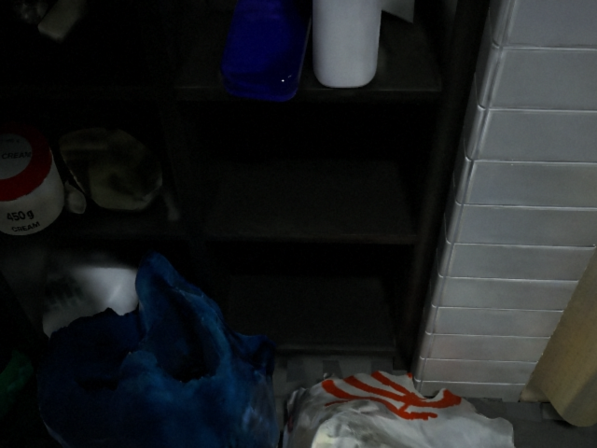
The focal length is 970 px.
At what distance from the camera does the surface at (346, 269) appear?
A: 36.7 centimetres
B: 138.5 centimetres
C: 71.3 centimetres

B: 138.5 centimetres

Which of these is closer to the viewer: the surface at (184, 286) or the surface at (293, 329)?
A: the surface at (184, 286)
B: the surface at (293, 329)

A: the surface at (184, 286)

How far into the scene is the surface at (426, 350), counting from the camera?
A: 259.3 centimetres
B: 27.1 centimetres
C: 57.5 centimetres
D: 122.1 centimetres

D: 122.1 centimetres

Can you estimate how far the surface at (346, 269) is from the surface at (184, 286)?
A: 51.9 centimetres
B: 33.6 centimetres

B: 33.6 centimetres

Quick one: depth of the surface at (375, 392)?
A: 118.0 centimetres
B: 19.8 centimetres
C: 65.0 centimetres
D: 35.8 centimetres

A: 118.0 centimetres

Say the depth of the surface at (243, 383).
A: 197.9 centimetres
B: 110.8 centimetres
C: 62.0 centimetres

B: 110.8 centimetres

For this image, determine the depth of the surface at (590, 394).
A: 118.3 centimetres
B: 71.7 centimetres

A: 118.3 centimetres

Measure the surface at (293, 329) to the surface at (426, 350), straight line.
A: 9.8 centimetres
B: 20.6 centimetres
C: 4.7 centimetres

B: 20.6 centimetres

